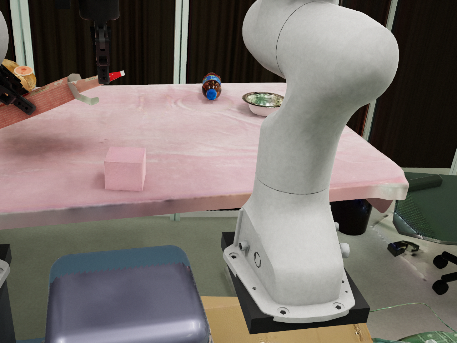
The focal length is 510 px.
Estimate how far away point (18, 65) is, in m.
1.389
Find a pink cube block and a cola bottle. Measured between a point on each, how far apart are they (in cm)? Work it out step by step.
Pink cube block: at (130, 167), depth ≈ 96.8 cm
Cola bottle: at (212, 82), depth ≈ 147.7 cm
Difference in the image plane ≈ 28.8 cm
Depth difference = 147.7 - 96.8 = 50.9 cm
Straight-line distance = sqrt(difference in the image plane^2 + depth difference^2) = sqrt(28.8^2 + 50.9^2) = 58.5 cm
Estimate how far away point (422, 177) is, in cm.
184.0
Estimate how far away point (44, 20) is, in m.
1.815
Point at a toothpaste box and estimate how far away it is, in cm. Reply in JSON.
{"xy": [46, 98], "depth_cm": 100.3}
